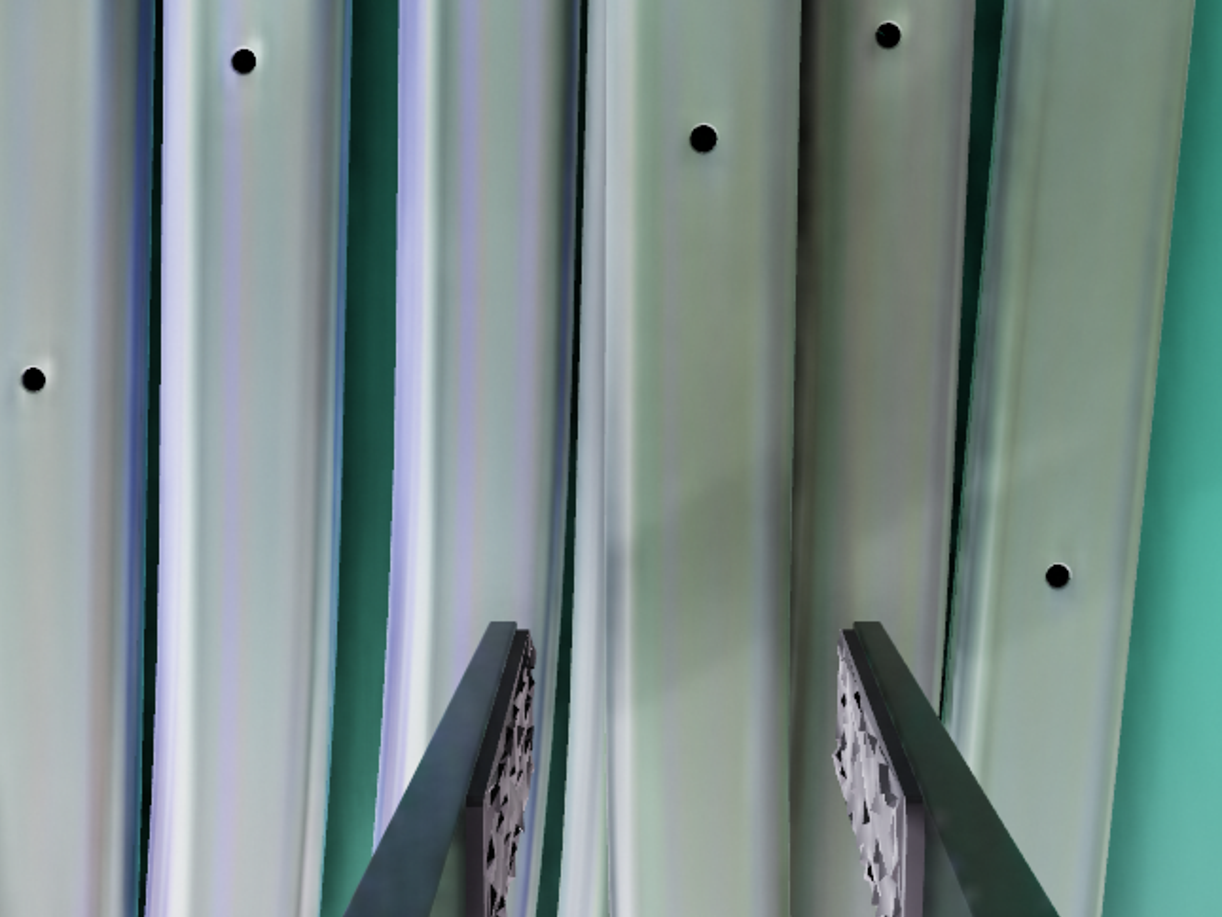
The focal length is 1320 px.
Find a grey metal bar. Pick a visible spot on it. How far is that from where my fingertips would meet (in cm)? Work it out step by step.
Where the fingertips would meet: at (685, 700), depth ≈ 19.4 cm
Grey metal bar: at (1058, 427), depth ≈ 20.8 cm
Ahead = object depth - fingertip depth = 20.8 - 19.4 = 1.4 cm
Right of the fingertips ≈ 5.9 cm
Down from the fingertips ≈ -3.9 cm
Total distance = √(ahead² + right² + down²) = √(1.4² + 5.9² + (-3.9)²) = 7.2 cm
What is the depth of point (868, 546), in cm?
21.0
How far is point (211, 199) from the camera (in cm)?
20.5
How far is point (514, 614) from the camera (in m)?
0.21
